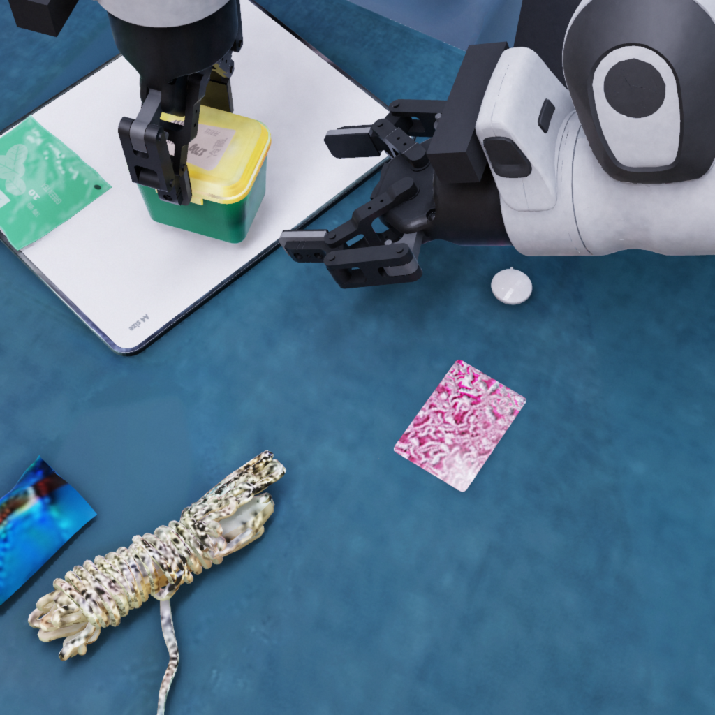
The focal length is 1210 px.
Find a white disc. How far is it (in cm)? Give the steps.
Pixel: (502, 283)
Edge pixels: (497, 273), (525, 300)
Span in pixels = √((525 - 497)² + (300 - 273)²) = 39 px
True span ≈ 2.9 cm
Distance from the camera = focal length · true span / span in pixels = 1210 · 2.9 / 39 = 90.0 cm
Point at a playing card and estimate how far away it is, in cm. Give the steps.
Pixel: (454, 424)
Edge pixels: (426, 402), (494, 448)
Span in pixels = √((494 - 426)² + (448 - 402)²) = 82 px
True span ≈ 5.6 cm
Distance from the camera = focal length · true span / span in pixels = 1210 · 5.6 / 82 = 82.6 cm
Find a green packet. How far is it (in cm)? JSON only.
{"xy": [49, 166], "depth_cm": 90.2}
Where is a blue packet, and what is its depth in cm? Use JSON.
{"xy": [42, 498], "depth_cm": 76.2}
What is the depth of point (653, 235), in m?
0.688
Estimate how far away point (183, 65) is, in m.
0.698
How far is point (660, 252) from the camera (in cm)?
70.5
